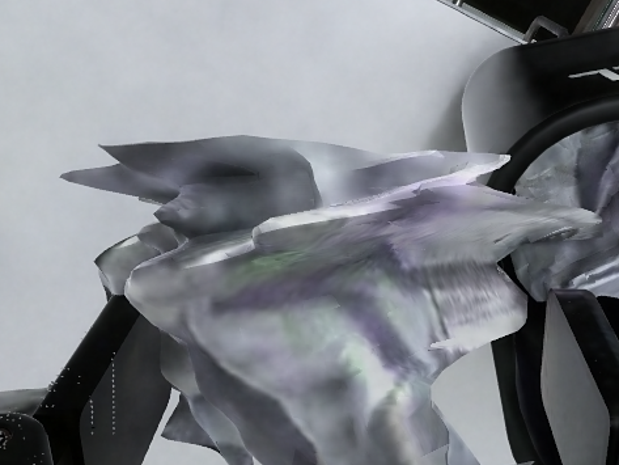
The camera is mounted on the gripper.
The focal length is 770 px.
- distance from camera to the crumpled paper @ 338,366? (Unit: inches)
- 3.7 in.
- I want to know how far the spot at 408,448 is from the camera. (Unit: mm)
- 89 mm.
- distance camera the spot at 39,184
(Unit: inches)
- 14.8 in.
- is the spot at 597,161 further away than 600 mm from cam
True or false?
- False.
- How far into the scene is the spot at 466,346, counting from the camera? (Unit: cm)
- 11.6 cm.
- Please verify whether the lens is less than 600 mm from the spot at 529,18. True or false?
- False.
